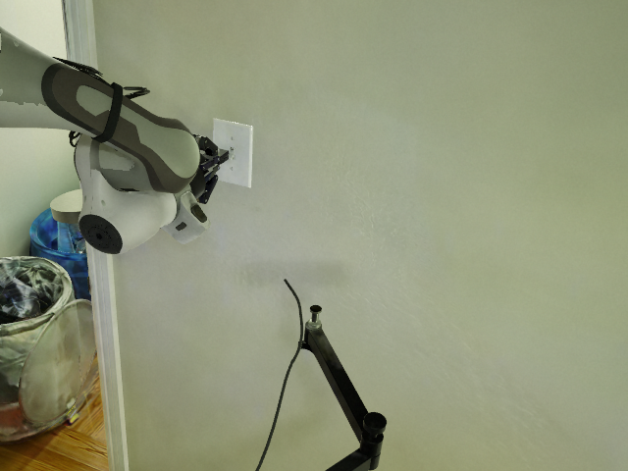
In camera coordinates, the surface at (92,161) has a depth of 0.899 meters.
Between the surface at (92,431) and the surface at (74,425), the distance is 0.075 meters.
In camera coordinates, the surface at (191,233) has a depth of 1.040 meters.
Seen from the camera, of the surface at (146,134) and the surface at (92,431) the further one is the surface at (92,431).
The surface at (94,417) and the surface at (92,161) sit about 1.701 meters from each other.
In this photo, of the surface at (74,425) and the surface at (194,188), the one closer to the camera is the surface at (194,188).
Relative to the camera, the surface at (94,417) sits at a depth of 2.345 meters.
